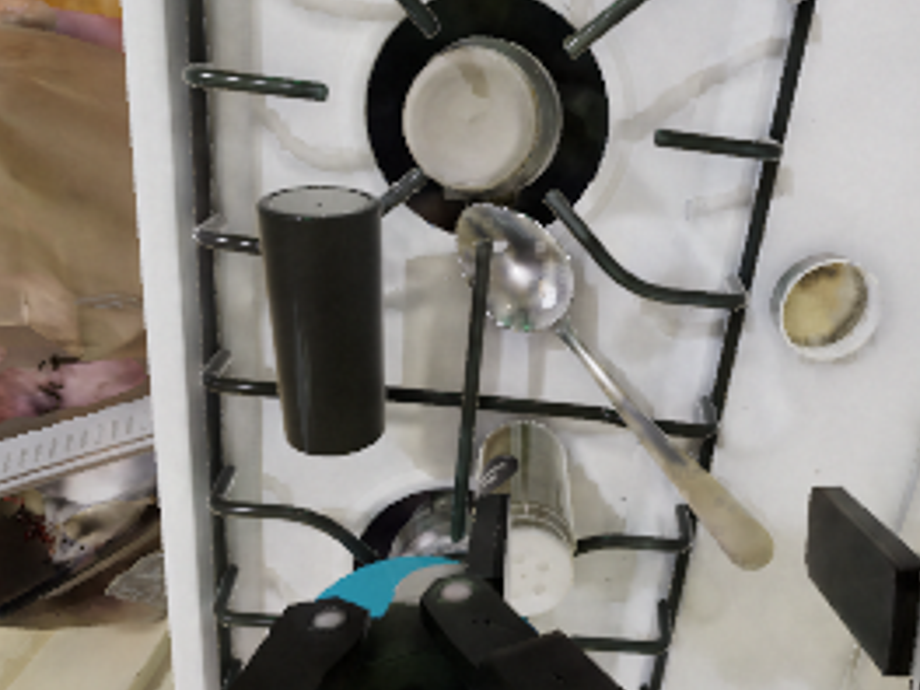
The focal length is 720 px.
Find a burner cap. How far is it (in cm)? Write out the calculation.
Location: (456, 117)
Edge pixels: (427, 65), (538, 176)
Size in pixels = √((538 − 427)² + (176 − 65)²) = 157 px
Physical size ≈ 6.3 cm
Distance = focal length × physical size / size in pixels = 720 × 6.3 / 157 = 28.9 cm
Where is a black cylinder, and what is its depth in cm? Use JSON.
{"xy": [334, 250], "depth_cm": 22.7}
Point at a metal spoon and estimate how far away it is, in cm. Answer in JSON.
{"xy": [526, 281], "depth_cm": 31.8}
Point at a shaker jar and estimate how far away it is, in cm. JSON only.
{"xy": [536, 488], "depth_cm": 29.3}
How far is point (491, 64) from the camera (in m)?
0.28
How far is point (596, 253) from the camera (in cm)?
27.0
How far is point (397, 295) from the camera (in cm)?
32.7
